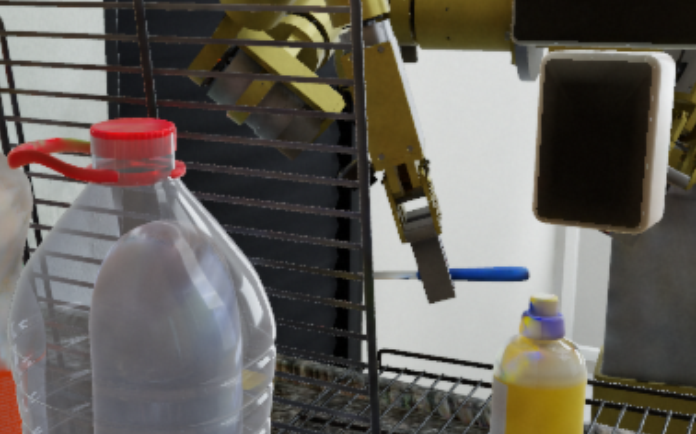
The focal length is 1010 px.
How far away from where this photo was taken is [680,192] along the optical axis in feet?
3.847

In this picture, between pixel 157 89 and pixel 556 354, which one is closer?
pixel 556 354

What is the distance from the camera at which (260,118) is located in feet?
3.352

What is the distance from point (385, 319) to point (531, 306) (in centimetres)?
185.2

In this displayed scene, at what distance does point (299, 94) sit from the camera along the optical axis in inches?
39.49

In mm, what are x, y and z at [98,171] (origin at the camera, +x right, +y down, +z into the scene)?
(-141, -25, 566)

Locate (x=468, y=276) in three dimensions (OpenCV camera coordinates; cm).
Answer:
(9.9, 4.9, 83.1)

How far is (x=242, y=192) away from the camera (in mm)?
1966

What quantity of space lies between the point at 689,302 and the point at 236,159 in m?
0.985

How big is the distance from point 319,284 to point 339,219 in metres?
0.155

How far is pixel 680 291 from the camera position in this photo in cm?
120.5

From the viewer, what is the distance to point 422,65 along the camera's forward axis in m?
2.500

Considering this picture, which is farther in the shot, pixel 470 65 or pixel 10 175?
pixel 470 65

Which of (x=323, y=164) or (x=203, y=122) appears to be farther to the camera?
(x=323, y=164)

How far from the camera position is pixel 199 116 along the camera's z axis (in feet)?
5.983

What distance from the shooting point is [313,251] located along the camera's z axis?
7.362 ft

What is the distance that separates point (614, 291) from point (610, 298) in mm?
11

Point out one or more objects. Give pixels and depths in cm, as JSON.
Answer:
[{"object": "large clear water jug", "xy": [104, 357], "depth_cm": 55.6}]
